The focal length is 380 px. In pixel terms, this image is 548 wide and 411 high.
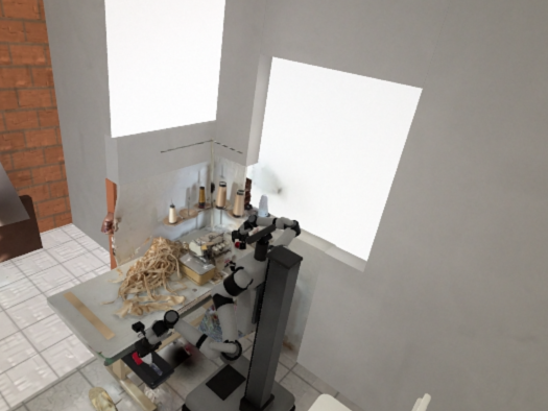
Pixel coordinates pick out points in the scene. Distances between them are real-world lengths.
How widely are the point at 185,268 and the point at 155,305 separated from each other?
29.4cm

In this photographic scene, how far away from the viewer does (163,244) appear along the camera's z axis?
7.201 ft

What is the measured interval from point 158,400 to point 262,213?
126.8 centimetres

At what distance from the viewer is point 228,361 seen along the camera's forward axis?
1516 millimetres

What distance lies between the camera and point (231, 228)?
2642 millimetres

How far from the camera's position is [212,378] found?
7.232ft

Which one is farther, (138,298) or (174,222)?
(174,222)

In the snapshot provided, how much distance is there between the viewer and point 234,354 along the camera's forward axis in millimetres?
1516

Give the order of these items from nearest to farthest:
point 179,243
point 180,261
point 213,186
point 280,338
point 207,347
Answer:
point 207,347 → point 280,338 → point 180,261 → point 179,243 → point 213,186

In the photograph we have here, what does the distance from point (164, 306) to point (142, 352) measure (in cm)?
36.8

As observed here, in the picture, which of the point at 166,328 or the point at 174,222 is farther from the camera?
the point at 174,222

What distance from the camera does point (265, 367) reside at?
6.113 ft

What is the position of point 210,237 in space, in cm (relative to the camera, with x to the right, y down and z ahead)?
(-37.5, 18.8, 219.7)

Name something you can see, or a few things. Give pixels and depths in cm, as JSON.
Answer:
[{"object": "flat tan strip", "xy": [82, 311], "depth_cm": 179.4}, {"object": "thread stand", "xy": [189, 214], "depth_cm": 239.3}, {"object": "wide beige fabric strip", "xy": [174, 298], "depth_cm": 197.1}, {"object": "flip flop", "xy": [103, 399], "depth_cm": 215.9}, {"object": "black tray", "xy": [144, 368], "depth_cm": 167.9}]

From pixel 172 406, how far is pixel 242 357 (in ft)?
1.623

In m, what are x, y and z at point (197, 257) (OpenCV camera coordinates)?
(-0.441, 0.300, 2.152)

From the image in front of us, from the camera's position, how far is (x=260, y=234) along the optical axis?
1.655m

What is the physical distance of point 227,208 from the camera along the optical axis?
2.487 metres
